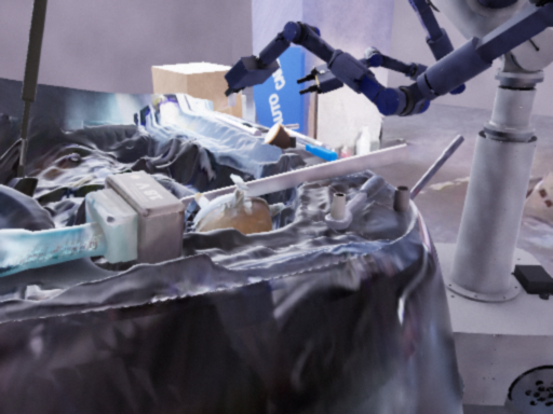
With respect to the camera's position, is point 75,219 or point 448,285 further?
point 448,285

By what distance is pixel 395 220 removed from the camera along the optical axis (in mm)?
773

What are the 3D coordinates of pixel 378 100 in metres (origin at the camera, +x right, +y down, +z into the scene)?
(0.241, -0.252, 1.135)

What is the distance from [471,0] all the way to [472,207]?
617 millimetres

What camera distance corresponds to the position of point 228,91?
1.440 m

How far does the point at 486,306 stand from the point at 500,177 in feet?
1.315

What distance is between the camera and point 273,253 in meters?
0.565

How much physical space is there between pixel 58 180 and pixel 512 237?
4.175ft

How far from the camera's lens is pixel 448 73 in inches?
41.05

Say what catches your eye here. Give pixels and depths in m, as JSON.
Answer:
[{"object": "long silver pipe", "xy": [290, 182], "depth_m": 0.960}, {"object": "ratchet", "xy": [378, 182], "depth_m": 0.872}, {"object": "thin dark rod", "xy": [449, 153], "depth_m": 1.831}]

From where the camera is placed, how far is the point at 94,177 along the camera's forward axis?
1.109 meters

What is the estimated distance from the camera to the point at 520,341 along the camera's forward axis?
134.9 centimetres

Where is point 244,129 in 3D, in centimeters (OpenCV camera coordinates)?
(-8.3, -20.0, 124.6)

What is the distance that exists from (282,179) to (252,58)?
0.532 m

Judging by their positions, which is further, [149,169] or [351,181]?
[149,169]

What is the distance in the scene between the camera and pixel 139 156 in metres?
1.340

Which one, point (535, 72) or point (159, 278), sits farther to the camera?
point (535, 72)

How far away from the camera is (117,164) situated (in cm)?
127.0
